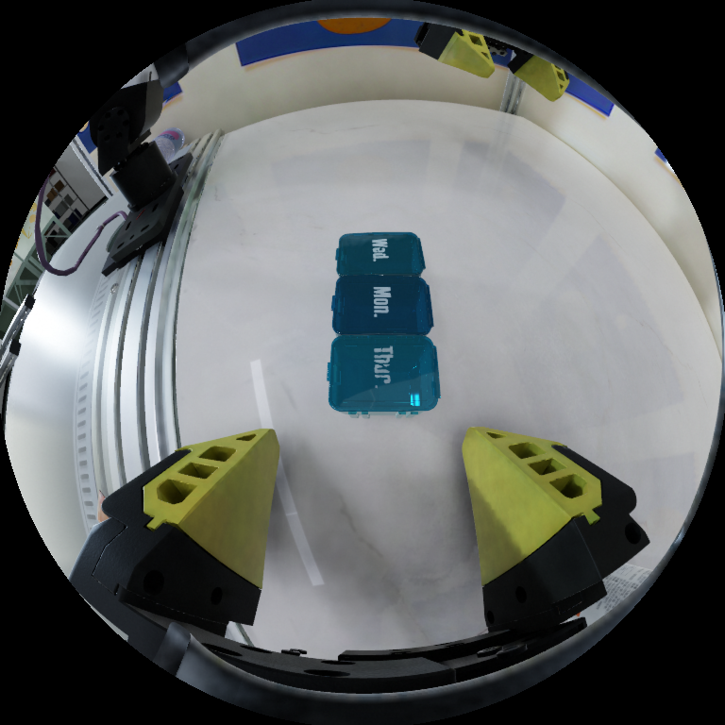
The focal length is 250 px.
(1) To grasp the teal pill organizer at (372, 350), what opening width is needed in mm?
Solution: 39 mm
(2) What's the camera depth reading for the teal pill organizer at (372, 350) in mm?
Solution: 92 mm
